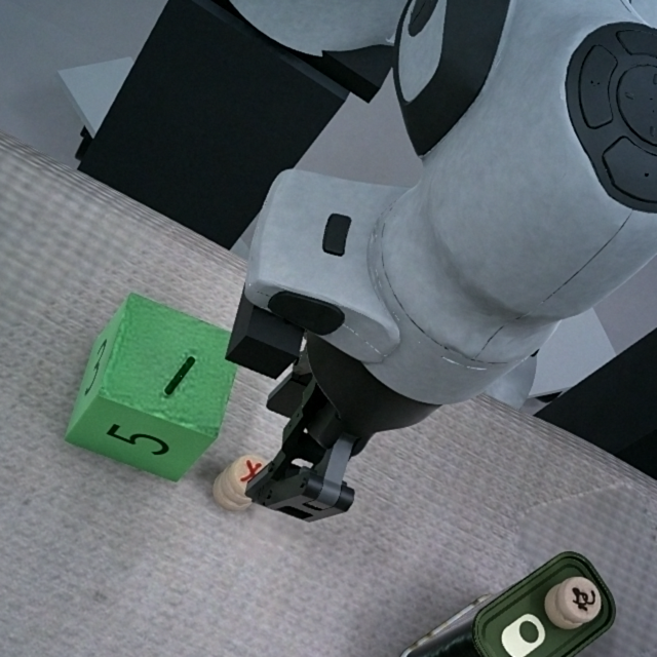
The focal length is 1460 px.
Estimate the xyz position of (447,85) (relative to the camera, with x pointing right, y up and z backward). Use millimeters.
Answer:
(47, 95, -573)

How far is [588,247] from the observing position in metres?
0.531

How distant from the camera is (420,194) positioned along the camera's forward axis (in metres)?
0.599

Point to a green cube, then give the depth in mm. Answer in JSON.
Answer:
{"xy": [172, 373], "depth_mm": 789}

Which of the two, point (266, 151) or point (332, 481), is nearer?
point (332, 481)

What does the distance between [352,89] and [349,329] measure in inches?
17.19

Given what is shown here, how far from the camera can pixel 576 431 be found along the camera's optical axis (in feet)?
4.359

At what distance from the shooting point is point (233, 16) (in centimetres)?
100.8

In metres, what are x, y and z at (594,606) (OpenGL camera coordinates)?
(0.143, -0.149, -0.786)

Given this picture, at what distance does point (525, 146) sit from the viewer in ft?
1.719

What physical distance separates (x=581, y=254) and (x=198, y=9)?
53.9 centimetres

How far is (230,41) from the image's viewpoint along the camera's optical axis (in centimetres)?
101.5

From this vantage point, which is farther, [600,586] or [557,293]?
[600,586]

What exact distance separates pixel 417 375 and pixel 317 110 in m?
0.451

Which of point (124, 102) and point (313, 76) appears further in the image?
point (124, 102)

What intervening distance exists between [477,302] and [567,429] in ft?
2.626

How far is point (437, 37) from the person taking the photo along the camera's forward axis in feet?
1.914

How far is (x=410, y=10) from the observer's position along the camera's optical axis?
2.058ft
